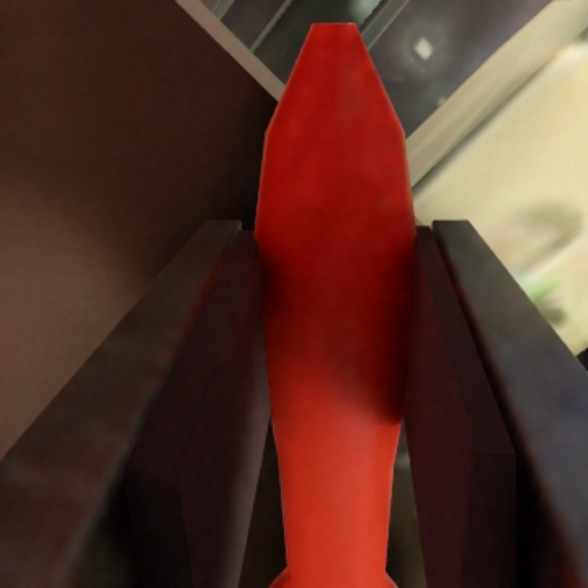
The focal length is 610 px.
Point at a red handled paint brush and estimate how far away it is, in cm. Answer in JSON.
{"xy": [337, 157], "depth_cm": 5.8}
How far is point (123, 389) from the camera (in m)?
0.039
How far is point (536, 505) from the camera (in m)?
0.031
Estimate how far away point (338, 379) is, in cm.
6.8
